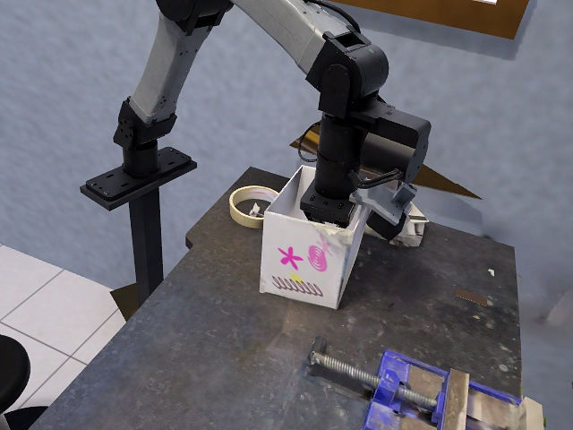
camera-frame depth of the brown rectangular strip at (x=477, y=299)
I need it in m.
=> 0.718
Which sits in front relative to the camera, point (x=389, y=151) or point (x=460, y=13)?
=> point (x=389, y=151)
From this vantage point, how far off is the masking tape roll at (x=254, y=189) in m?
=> 0.854
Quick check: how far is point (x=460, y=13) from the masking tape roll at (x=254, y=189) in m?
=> 0.492
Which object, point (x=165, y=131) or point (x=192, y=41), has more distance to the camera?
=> point (x=165, y=131)
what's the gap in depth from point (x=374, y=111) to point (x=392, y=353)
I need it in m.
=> 0.086
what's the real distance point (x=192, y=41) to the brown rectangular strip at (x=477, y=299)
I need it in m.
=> 0.569
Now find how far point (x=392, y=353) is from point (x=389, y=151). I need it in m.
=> 0.270
